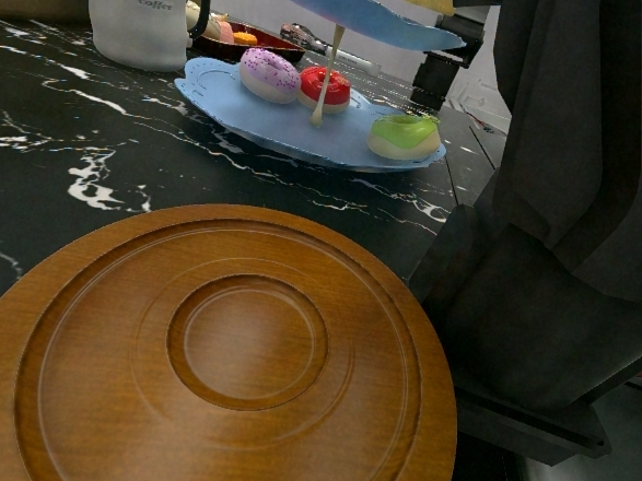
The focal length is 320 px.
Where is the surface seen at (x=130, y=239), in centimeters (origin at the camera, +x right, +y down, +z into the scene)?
(-5.5, 0.0, 9.3)

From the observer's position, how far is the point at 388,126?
0.286 m

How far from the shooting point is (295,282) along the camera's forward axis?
0.101 metres

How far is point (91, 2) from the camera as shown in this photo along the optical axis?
0.298 metres

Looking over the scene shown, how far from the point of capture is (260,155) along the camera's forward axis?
0.249 m

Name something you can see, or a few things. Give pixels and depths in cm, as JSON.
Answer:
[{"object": "green donut", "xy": [392, 131], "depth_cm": 28.3}, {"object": "purple donut", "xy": [270, 73], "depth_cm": 32.6}]

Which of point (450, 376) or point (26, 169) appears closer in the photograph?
point (450, 376)

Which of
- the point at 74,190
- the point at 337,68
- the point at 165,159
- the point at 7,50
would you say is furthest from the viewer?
the point at 337,68

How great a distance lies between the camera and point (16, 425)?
0.055m

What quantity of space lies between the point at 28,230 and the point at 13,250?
13 mm

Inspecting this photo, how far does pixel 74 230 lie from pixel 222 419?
122 mm

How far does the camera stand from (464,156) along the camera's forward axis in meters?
0.425

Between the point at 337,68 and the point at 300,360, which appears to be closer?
the point at 300,360

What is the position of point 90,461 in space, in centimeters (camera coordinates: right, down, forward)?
(-3.9, 3.8, 5.5)

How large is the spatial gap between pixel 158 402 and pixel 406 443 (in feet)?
0.174

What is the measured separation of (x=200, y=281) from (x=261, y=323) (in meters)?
0.021

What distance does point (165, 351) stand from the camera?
0.074 metres

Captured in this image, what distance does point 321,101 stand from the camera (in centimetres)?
31.4
